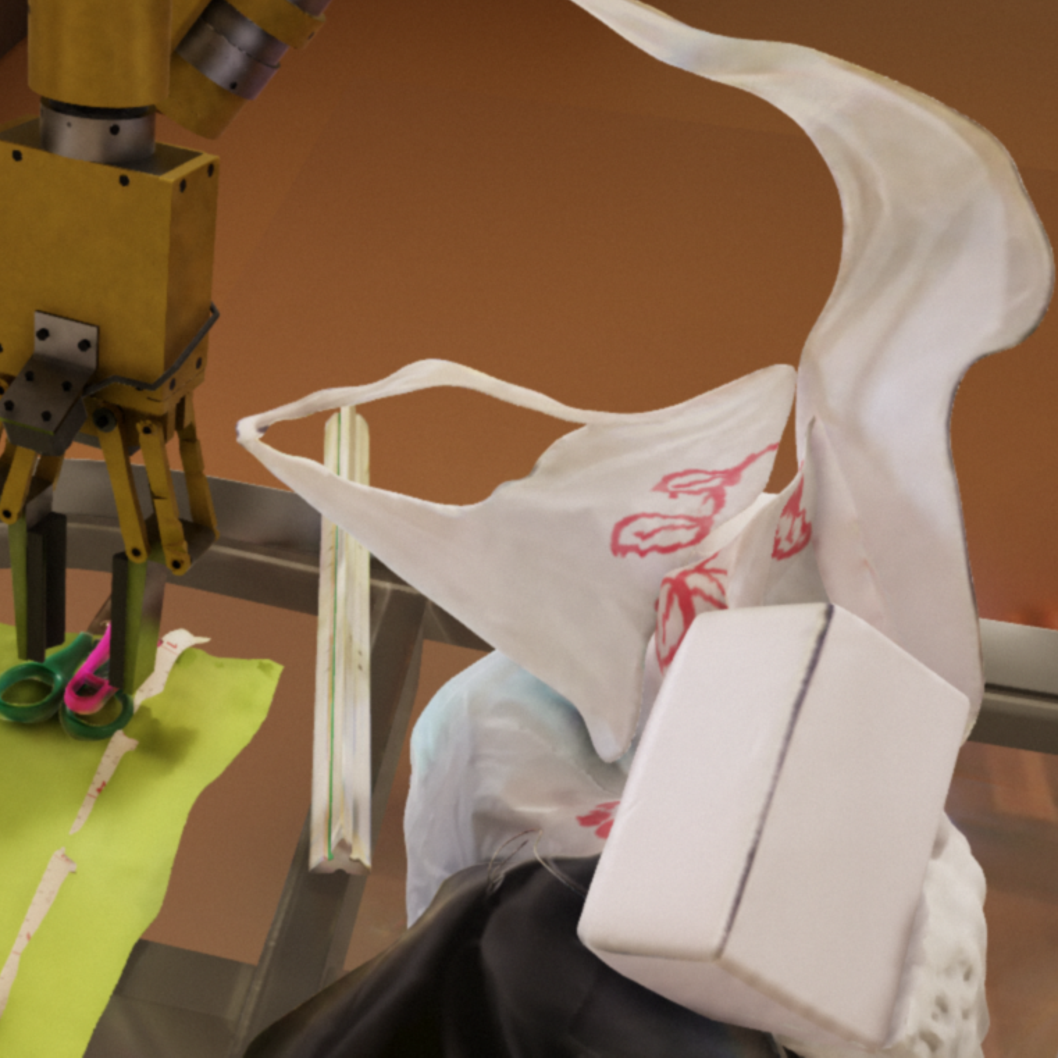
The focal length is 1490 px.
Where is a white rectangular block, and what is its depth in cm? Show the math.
Position in the image: (765, 730)
Edge pixels: (722, 1021), (827, 602)
Apparent size = √((827 - 722)² + (1021 - 602)²) = 432 px
Actual size ≈ 13.1 cm
Distance = focal length · actual size / apparent size = 1490 · 13.1 / 432 = 45.2 cm
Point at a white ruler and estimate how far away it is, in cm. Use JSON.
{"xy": [335, 823], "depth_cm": 61.9}
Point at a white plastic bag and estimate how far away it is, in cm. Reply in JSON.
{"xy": [925, 306], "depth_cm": 55.5}
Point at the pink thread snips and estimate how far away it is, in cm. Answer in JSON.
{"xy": [104, 691], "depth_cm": 67.3}
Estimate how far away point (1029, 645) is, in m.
0.767
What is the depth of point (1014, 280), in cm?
53.4
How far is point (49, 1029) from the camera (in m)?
0.549
